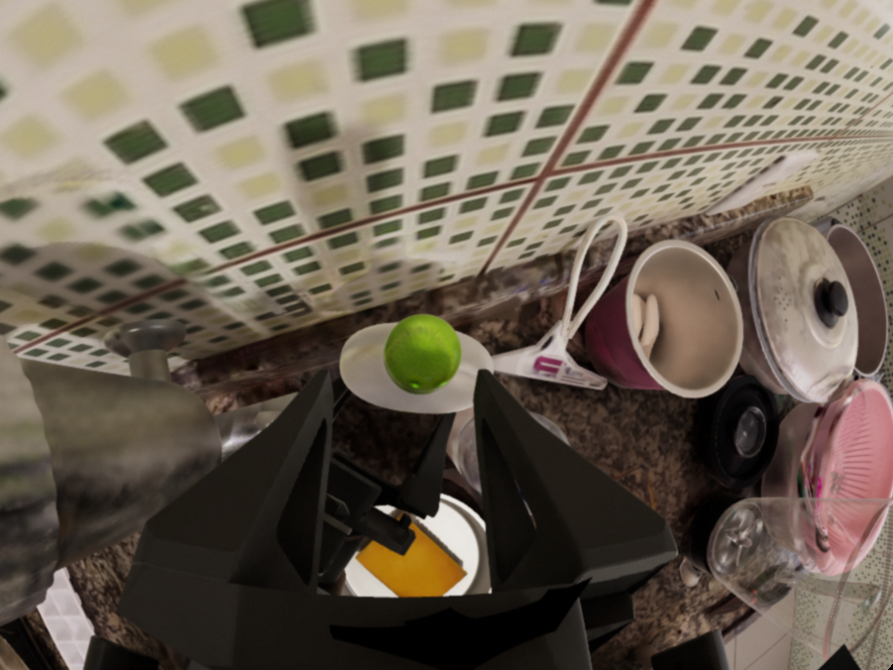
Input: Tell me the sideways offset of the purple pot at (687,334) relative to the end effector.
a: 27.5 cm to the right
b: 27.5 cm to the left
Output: a
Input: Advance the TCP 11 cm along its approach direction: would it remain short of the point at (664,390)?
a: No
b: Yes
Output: b
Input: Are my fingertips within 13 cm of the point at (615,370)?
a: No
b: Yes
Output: a
